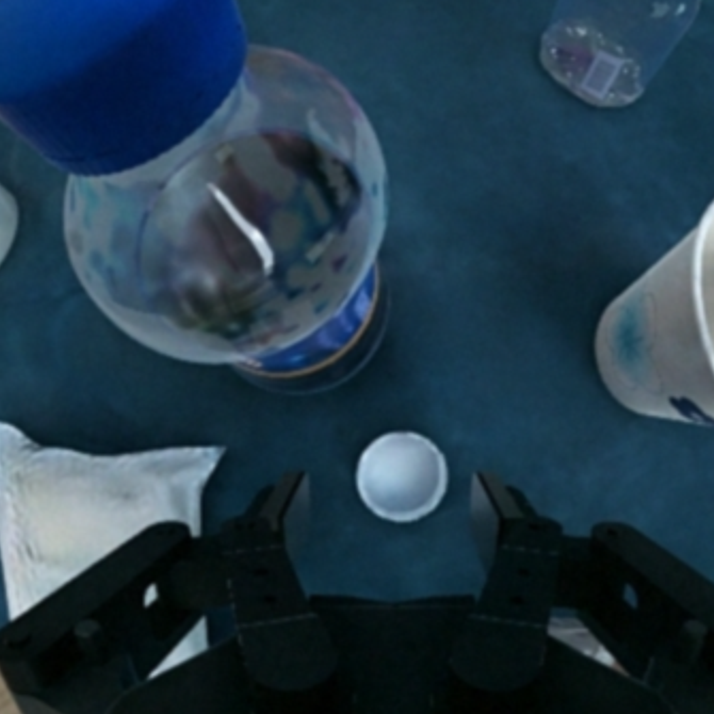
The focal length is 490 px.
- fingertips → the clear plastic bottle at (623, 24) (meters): 0.20
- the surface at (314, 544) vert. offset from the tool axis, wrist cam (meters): 0.03 down
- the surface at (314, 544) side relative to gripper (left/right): left
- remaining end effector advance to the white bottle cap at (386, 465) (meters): 0.03
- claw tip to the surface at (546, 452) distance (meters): 0.07
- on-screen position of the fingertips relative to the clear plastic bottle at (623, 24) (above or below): below
